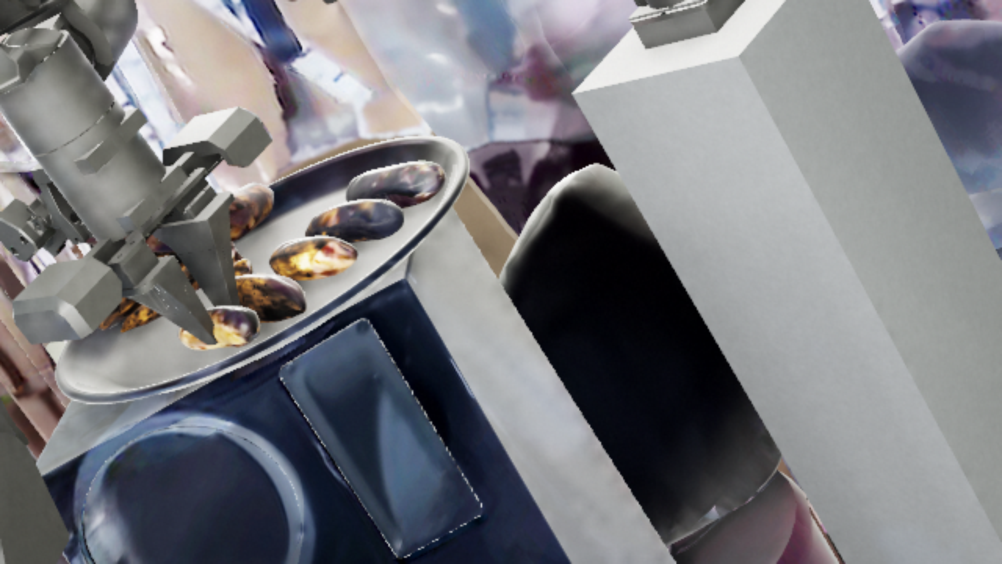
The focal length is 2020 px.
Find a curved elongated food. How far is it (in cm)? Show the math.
Location: (240, 334)
Endpoints: (217, 307), (219, 347)
Apparent size = √((219 - 217)² + (347 - 307)²) = 40 px
True size ≈ 2.4 cm
Depth = focal length · true size / apparent size = 2020 · 2.4 / 40 = 121.2 cm
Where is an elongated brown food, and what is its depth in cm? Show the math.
Location: (306, 254)
Endpoints: (313, 236), (313, 280)
Apparent size = 280 - 236 = 44 px
True size ≈ 2.7 cm
Depth = focal length · true size / apparent size = 2020 · 2.7 / 44 = 124.0 cm
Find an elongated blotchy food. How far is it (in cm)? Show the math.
Location: (329, 221)
Endpoints: (352, 202), (356, 242)
Apparent size = √((356 - 352)² + (242 - 202)²) = 40 px
True size ≈ 2.6 cm
Depth = focal length · true size / apparent size = 2020 · 2.6 / 40 = 131.3 cm
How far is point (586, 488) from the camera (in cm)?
138.9
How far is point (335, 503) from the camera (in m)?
1.25
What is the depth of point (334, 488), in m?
1.25
